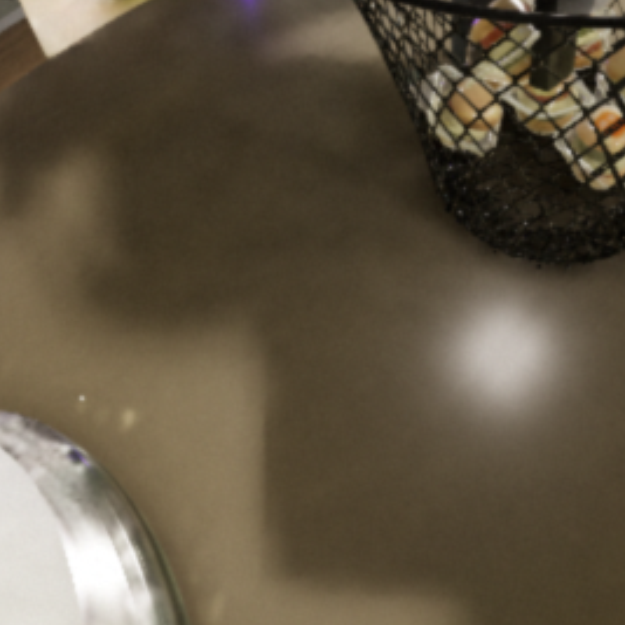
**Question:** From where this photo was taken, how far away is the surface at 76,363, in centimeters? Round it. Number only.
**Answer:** 22

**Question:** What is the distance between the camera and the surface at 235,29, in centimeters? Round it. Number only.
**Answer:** 35

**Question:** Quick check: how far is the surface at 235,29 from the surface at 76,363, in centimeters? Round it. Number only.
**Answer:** 26

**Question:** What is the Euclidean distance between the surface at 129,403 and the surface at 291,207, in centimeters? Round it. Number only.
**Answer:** 11

